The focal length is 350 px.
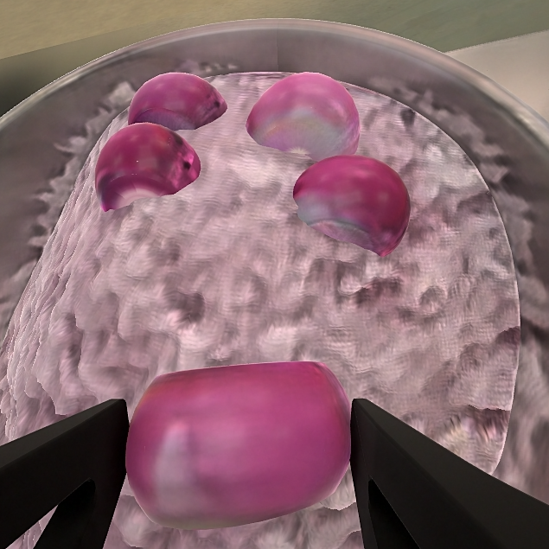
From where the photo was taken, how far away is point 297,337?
0.368 ft

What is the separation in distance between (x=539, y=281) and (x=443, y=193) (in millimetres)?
52

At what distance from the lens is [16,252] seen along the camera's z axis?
0.696 feet

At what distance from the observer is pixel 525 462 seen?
0.12 m

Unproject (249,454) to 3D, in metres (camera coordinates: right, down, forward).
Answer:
(-0.004, 0.030, 0.059)

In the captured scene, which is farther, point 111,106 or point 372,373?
point 111,106

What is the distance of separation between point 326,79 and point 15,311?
211 millimetres

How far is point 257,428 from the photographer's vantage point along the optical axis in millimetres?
60

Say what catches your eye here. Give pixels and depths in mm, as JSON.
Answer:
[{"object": "onion", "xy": [231, 469], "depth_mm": 58}]

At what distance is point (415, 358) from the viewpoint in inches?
4.95

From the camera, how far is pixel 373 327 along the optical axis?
0.12 meters

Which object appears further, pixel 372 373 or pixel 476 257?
pixel 476 257

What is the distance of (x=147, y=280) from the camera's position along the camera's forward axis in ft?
0.36

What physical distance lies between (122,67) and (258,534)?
0.787 feet

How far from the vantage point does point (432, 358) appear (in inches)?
5.03

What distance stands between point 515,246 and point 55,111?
0.25 meters

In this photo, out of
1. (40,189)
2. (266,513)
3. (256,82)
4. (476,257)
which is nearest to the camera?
(266,513)

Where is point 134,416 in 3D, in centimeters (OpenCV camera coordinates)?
(-2.9, 3.0, 7.3)
